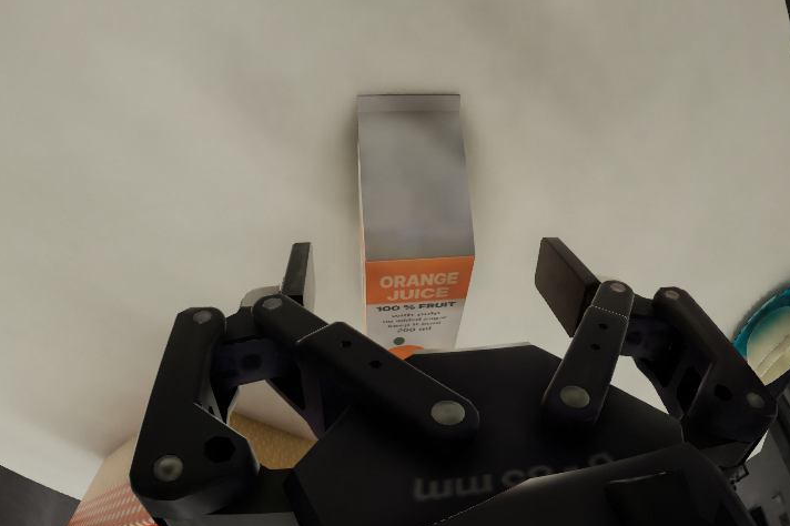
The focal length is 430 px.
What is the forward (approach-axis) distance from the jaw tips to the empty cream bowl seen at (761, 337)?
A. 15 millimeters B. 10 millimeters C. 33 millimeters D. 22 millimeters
C
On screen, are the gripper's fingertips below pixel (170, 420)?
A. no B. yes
A
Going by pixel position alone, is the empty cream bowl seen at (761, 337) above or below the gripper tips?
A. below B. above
A
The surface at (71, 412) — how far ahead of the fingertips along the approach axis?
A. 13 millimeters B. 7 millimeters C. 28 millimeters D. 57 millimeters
D
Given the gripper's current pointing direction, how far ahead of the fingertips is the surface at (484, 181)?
14 millimeters
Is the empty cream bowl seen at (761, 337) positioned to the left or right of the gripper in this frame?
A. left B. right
B
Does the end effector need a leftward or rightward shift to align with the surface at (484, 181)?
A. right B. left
A
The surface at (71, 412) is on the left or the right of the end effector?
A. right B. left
B
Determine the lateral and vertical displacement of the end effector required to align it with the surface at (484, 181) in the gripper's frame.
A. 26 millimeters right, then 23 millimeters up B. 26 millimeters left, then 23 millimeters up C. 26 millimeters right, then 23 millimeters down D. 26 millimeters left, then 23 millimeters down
A
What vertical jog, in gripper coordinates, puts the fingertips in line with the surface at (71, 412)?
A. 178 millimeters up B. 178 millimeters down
B
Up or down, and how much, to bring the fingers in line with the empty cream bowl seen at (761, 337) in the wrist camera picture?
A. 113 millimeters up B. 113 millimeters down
B
